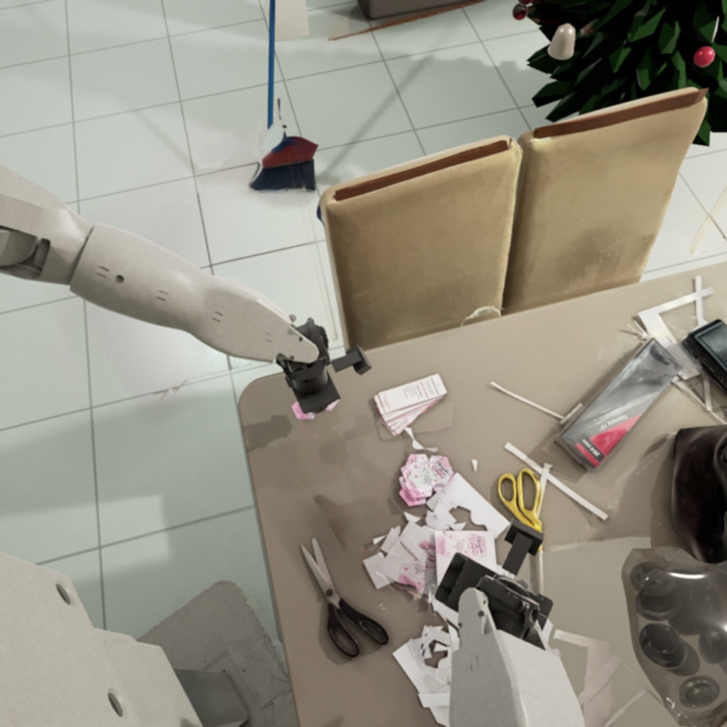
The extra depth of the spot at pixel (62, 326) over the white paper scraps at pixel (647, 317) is 1.026 metres.
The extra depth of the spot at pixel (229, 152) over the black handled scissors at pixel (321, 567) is 1.627 metres.
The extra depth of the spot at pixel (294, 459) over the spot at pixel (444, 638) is 0.147 metres.
